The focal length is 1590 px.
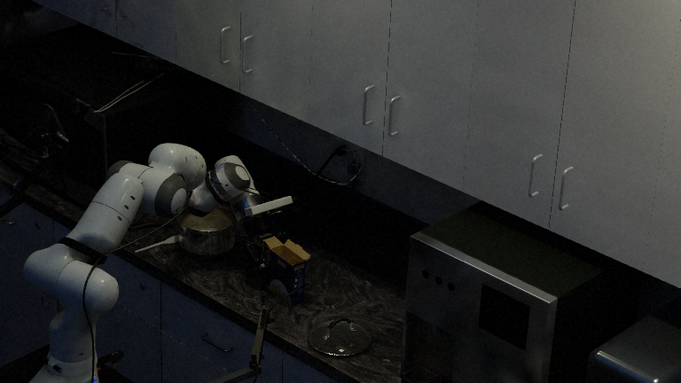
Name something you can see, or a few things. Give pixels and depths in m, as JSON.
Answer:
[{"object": "cabinet drawer", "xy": [210, 343], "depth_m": 4.338}, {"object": "cupboard door", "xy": [434, 42], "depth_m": 3.834}, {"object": "blue cardboard box", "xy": [284, 263], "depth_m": 4.255}]

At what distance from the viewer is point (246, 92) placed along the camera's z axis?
4.379m

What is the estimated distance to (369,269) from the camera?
4473 millimetres

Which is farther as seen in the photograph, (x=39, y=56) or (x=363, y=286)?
(x=39, y=56)

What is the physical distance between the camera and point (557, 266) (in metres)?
3.704

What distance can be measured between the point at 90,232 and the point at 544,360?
3.646ft

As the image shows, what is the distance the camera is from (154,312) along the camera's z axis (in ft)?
14.863

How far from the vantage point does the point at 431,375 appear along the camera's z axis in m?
3.941

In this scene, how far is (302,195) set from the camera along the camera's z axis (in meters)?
4.693

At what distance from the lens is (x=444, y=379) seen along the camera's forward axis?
391.0 centimetres

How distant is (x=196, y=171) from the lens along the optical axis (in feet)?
13.295

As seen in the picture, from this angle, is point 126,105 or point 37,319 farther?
point 37,319

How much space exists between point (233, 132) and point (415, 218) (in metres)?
0.760

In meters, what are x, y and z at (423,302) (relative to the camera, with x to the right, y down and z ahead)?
(0.201, 0.270, 3.846)

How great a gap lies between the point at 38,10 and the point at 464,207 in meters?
1.633

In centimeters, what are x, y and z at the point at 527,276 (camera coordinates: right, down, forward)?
(43.1, 19.5, 365.8)

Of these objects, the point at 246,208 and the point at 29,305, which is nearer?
the point at 246,208

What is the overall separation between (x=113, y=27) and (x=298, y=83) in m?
0.772
